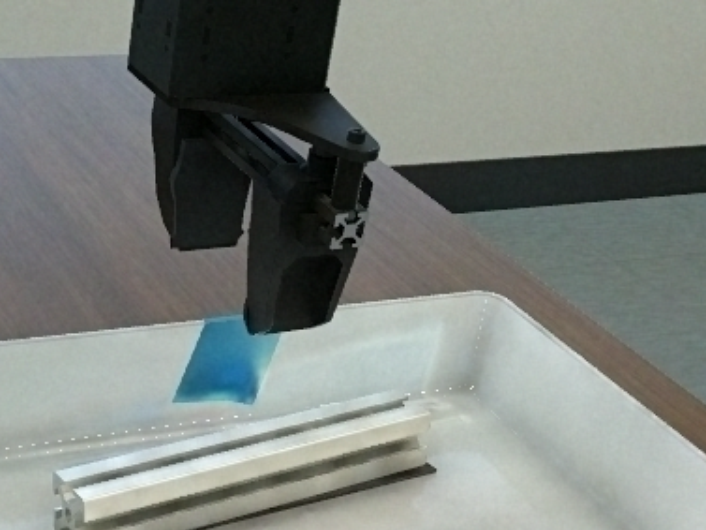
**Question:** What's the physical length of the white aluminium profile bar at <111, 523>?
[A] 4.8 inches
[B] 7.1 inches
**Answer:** [A] 4.8 inches

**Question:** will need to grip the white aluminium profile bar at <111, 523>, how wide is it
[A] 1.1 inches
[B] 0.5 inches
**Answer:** [A] 1.1 inches

